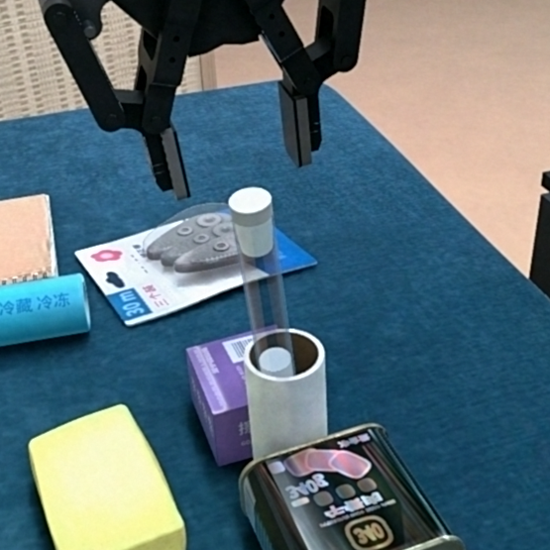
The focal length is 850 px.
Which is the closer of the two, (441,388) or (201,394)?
(201,394)

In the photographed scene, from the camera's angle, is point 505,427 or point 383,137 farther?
point 383,137

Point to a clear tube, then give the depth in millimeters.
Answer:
(253,258), 420 millimeters

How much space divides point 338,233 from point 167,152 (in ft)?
1.382

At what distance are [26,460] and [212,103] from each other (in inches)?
23.34

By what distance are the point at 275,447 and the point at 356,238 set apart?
31.1cm

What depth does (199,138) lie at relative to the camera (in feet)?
3.150

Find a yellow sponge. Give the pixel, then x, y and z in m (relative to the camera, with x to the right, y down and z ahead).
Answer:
(104, 488), at (-0.098, 0.122, 0.491)

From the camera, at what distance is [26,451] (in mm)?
566

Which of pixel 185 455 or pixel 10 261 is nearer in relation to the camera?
pixel 185 455

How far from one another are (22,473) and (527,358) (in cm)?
36.1

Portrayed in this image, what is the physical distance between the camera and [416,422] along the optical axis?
57.3 centimetres

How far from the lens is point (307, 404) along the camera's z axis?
482mm

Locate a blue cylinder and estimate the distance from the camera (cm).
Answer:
(46, 308), 63.8 cm

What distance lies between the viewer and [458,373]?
2.011ft

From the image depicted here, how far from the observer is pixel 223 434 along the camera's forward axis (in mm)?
534

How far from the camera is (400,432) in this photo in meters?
0.566

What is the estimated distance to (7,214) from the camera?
80.9 centimetres

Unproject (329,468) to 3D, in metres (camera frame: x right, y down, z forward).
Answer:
(0.031, 0.108, 0.479)

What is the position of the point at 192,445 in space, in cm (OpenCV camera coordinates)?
(-5.4, 11.2, 56.4)
